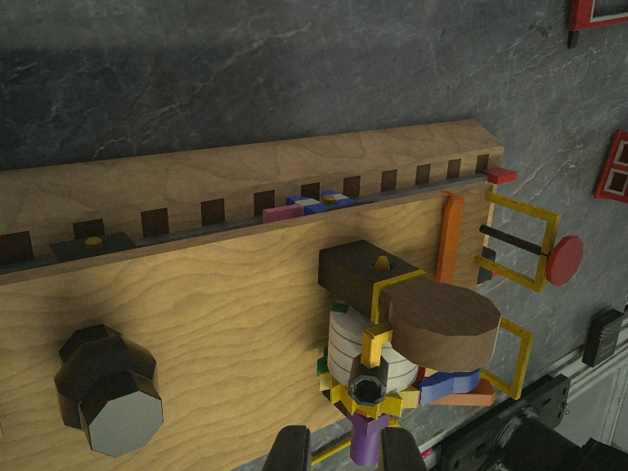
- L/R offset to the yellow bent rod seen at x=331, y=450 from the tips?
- Left: 2 mm
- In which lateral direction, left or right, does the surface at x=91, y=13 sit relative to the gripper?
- Left
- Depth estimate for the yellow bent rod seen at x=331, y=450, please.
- Around 402 mm
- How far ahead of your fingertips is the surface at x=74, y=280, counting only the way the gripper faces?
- Around 66 mm
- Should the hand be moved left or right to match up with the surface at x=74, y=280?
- Left
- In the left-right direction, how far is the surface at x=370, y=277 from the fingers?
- Right: 11 mm
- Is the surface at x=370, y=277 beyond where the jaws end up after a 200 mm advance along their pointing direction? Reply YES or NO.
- NO
